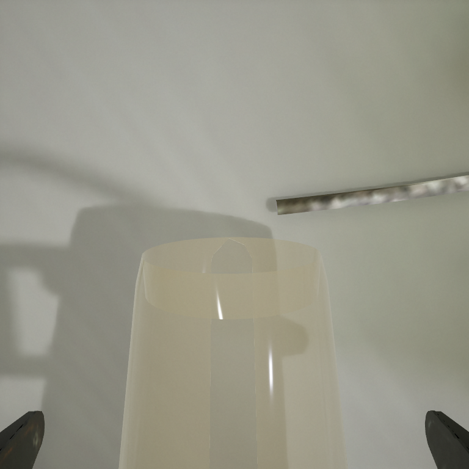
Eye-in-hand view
The lateral move that lines the hand up with the thin silver strip at (300, 207) is 0.016 m right.
Depth aside, aligning with the point at (302, 199) needs a move of 0.017 m right and 0.043 m up.
Counting only the direction the gripper points, the thin silver strip at (300, 207) is ahead of the jaw tips by 0.021 m.
The lateral and vertical move bringing the gripper in line with the point at (288, 203) is 0.013 m right and 0.042 m up.
Relative to where the gripper currently aims, the point at (334, 196) lies 0.024 m right and 0.044 m up.
